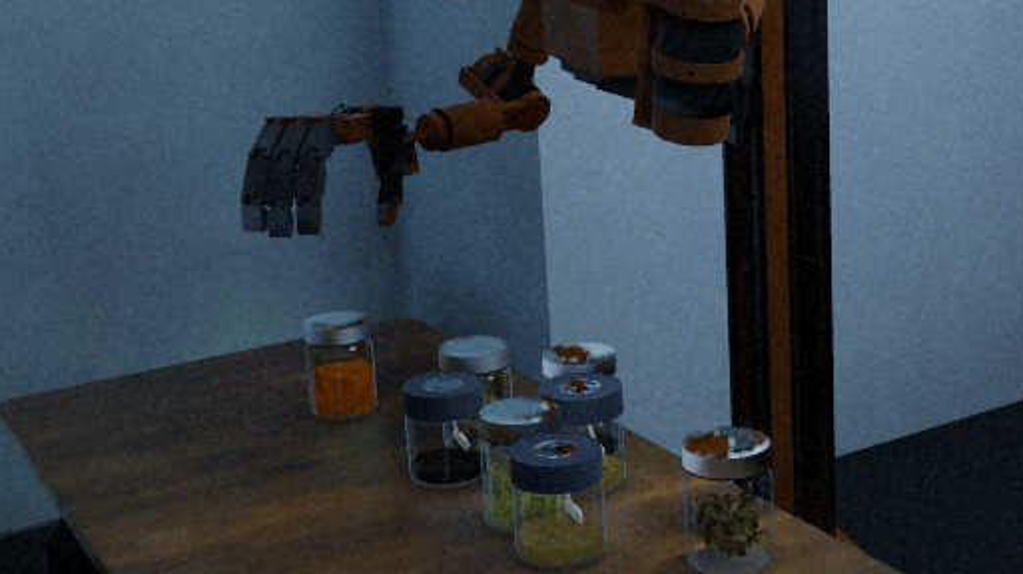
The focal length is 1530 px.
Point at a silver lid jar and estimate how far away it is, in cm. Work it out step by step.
Location: (345, 379)
Edge pixels: (338, 346), (345, 418)
Span in the image = √((345 - 338)² + (418 - 346)²) = 72 px
Real span ≈ 9.0 cm
Depth = focal length · real span / span in the image = 1530 · 9.0 / 72 = 191.2 cm
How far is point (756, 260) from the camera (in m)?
2.179
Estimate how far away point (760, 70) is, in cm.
211.5
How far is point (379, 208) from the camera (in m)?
2.190
